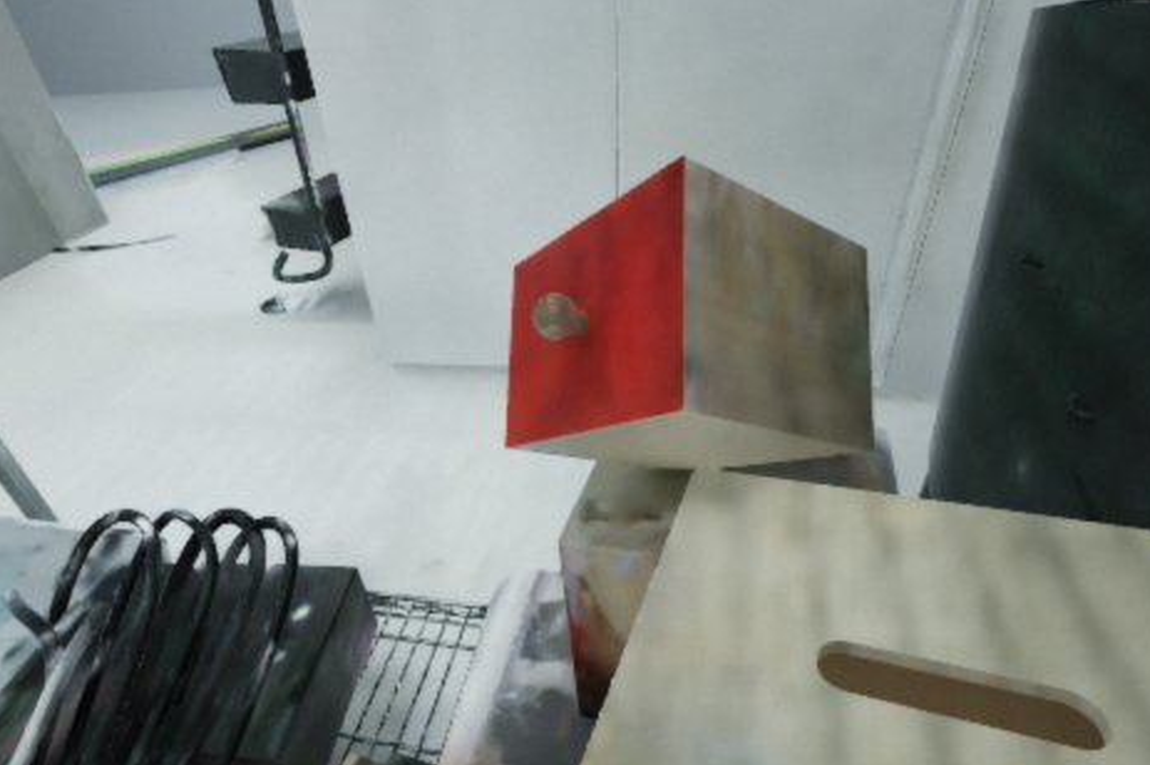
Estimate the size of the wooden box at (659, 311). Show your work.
Actual span ≈ 15.6 cm
Edges: (512, 311), (869, 311)
Span in the image = 869 − 512 = 357 px
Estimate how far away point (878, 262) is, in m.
1.009
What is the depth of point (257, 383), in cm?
126.4
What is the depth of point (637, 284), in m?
0.239
